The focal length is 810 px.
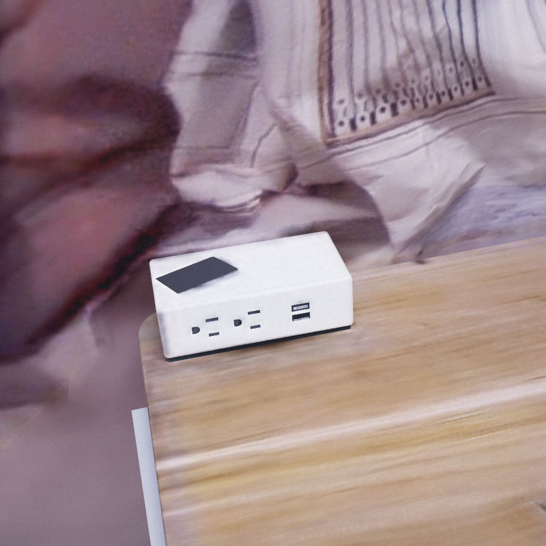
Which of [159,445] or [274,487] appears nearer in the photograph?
[274,487]

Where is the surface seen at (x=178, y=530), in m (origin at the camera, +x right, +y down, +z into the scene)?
(-0.054, 0.147, 0.465)

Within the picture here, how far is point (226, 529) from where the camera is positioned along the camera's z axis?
0.463 metres

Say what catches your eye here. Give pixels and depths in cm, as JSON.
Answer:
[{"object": "white box", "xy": [272, 302], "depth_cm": 57.8}]

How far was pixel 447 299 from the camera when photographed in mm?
630

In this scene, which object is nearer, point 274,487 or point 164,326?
point 274,487

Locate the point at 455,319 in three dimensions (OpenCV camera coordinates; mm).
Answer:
(136, 35, 609)

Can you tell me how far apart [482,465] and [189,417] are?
0.623 ft

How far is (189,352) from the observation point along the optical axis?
1.921ft

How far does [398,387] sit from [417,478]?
0.079m

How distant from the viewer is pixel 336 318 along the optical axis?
1.957 ft

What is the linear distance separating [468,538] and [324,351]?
0.181m

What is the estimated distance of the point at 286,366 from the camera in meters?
0.577

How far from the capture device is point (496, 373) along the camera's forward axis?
1.825 ft

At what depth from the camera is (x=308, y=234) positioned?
2.082 feet

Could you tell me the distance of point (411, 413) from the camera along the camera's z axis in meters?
0.530

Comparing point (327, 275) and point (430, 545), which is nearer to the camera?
point (430, 545)
